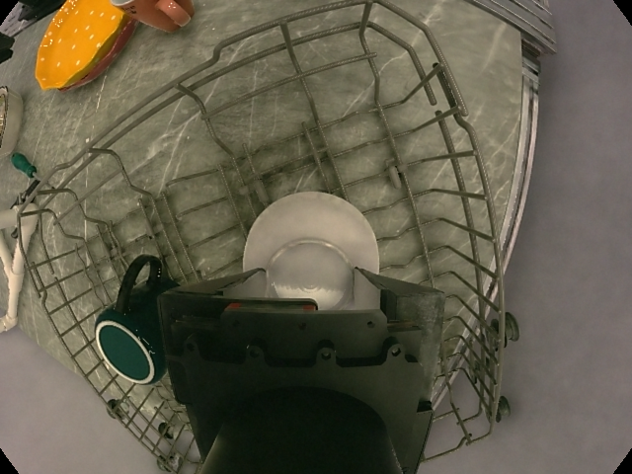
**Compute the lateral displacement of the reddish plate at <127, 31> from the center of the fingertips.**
8.5 inches left

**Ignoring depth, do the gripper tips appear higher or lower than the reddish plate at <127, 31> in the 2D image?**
lower

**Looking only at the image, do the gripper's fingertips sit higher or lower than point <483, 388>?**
higher

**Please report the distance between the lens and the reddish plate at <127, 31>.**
~7.1 inches

